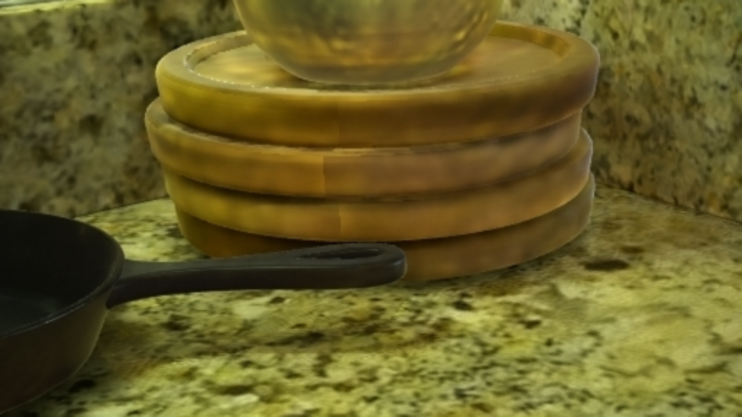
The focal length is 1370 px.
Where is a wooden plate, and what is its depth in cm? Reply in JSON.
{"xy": [200, 164], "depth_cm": 54.0}
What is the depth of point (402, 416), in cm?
43.0
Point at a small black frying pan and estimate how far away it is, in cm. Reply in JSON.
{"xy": [63, 272], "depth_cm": 52.3}
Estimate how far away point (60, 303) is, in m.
0.519
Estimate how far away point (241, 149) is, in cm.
52.6
